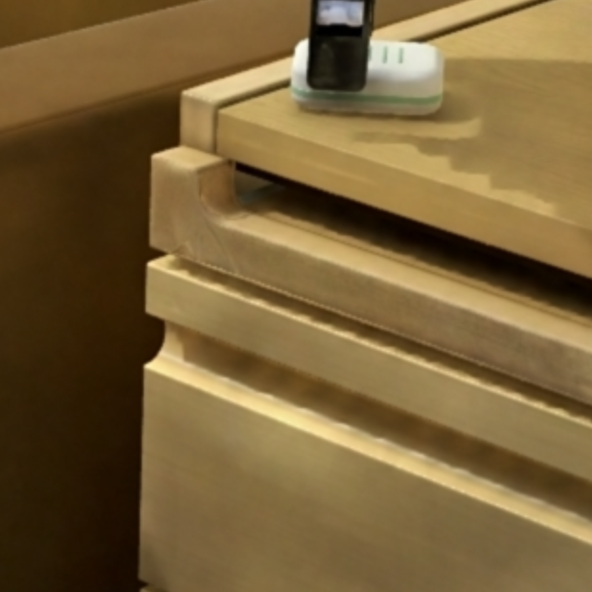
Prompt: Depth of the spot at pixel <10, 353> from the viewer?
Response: 1.100 m.

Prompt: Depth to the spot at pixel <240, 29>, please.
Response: 1.225 m.

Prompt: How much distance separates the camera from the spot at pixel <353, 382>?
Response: 0.968 m.

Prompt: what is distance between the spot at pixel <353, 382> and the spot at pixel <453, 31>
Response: 0.205 m.

